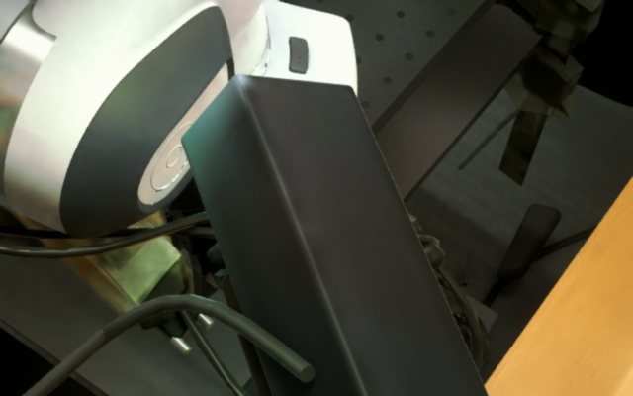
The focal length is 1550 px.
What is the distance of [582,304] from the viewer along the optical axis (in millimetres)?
966

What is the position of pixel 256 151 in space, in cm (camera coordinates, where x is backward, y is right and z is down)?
(-41.9, -1.6, -1.2)

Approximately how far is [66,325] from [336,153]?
21.85 inches

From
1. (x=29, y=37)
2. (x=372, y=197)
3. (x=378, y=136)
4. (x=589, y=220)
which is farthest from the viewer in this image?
(x=589, y=220)

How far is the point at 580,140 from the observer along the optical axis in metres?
2.06

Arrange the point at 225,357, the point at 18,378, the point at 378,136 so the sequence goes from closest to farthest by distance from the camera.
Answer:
the point at 225,357 → the point at 378,136 → the point at 18,378

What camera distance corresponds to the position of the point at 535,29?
1.09m

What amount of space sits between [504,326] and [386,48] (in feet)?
3.00

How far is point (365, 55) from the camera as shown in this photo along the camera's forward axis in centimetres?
105.5

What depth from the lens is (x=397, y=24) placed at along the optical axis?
1070 mm

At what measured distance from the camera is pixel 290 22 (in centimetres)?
75.3

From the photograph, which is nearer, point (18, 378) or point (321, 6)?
point (321, 6)

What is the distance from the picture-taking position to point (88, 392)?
5.676 feet

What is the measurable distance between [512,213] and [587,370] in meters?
1.06

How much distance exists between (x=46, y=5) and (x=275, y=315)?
0.24 meters

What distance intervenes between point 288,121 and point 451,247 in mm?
1552

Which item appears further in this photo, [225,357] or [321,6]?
[321,6]

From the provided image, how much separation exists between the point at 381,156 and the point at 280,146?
0.113ft

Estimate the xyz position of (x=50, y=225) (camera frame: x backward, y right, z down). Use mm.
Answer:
(-625, -107, 11)

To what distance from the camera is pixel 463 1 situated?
3.556ft

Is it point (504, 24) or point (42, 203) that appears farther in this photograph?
point (504, 24)

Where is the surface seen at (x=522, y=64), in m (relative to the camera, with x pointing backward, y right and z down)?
(-1.094, 0.145, -0.094)

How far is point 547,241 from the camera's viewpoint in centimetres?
198.1
